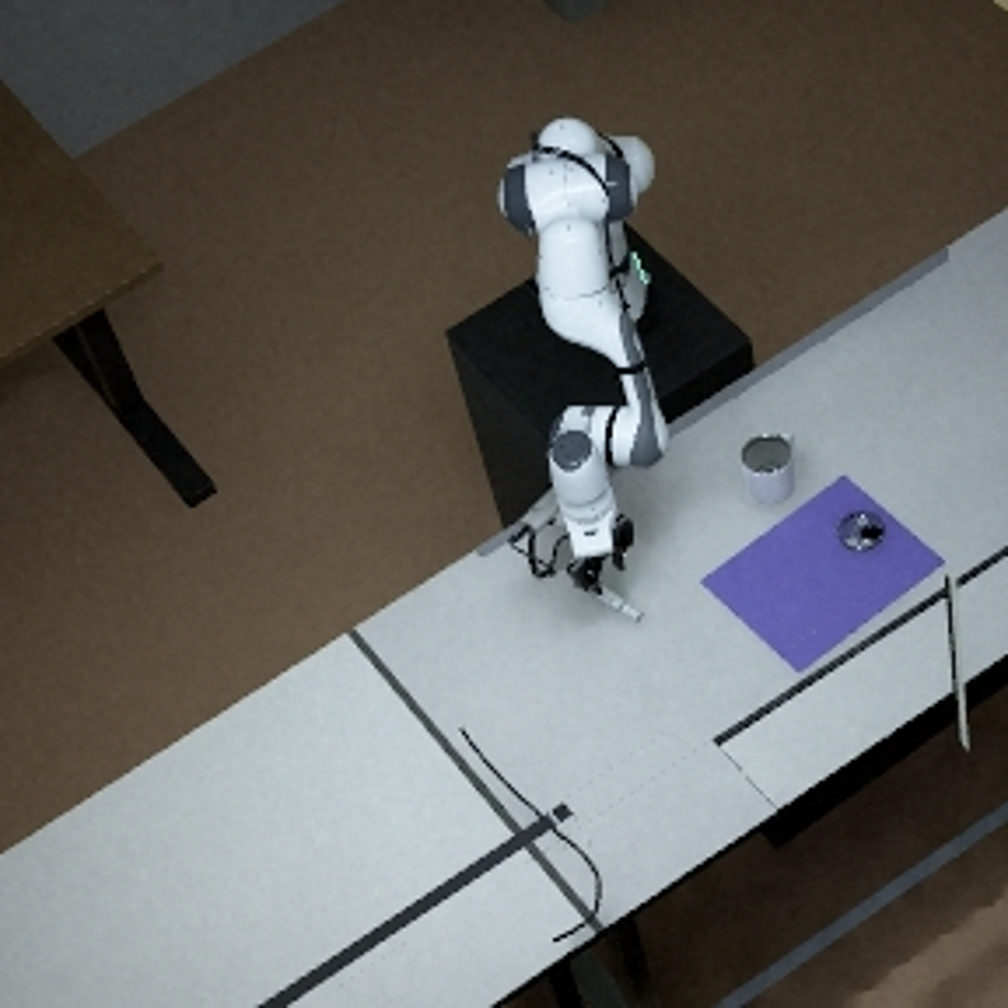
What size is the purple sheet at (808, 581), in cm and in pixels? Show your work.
Actual size ≈ 32.2 cm
Endpoints: (749, 627), (893, 518)
Size in pixels = √((893 - 749)² + (627 - 518)²) = 181 px
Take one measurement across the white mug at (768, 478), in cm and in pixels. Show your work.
Actual size ≈ 12.0 cm
Endpoints: (768, 434), (768, 503)
Size in pixels = 503 - 434 = 69 px
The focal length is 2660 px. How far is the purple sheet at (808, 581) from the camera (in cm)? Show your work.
Distance = focal length × actual size / size in pixels = 2660 × 32.2 / 181 = 473.2 cm
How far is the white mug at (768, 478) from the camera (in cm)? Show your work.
Distance = focal length × actual size / size in pixels = 2660 × 12.0 / 69 = 462.6 cm
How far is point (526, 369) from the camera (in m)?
4.916
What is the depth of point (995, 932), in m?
4.806
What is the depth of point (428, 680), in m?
4.482
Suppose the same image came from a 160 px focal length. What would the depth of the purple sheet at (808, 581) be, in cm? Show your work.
Distance = focal length × actual size / size in pixels = 160 × 32.2 / 181 = 28.5 cm
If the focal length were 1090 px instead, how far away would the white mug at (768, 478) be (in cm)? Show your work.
Distance = focal length × actual size / size in pixels = 1090 × 12.0 / 69 = 189.6 cm
